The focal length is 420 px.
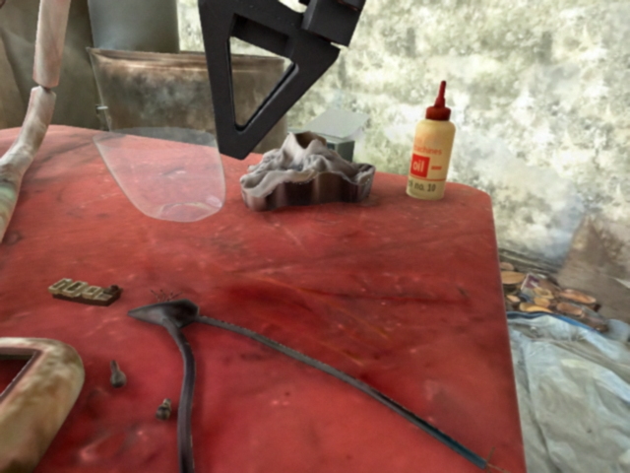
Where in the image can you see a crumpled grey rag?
[300, 165]

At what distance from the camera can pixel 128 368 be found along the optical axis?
0.191m

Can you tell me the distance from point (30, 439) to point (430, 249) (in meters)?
0.269

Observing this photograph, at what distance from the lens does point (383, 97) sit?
1902mm

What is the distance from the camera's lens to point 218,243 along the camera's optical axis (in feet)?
1.035

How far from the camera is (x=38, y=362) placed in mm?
168

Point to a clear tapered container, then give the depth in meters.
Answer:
[160,166], 0.304 meters

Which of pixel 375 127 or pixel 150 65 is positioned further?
pixel 375 127

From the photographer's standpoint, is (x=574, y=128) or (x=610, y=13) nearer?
(x=610, y=13)

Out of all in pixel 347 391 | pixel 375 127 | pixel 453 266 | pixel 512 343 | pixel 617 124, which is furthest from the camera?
pixel 375 127

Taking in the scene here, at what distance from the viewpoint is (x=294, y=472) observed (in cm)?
14.9

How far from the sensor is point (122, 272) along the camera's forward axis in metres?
0.269

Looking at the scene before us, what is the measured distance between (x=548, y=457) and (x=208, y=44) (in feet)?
3.366

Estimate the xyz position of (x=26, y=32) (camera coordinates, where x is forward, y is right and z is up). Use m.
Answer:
(0.938, -0.646, 0.456)

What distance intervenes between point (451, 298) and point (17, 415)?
22.4cm

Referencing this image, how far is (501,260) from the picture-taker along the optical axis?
1766mm

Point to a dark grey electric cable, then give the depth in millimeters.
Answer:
[178,311], 219 millimeters

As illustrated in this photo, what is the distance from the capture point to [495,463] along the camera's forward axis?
0.157 m

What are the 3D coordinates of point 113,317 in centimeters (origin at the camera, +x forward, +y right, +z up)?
(22.5, -10.8, -4.4)

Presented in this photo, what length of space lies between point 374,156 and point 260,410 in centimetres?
192.4
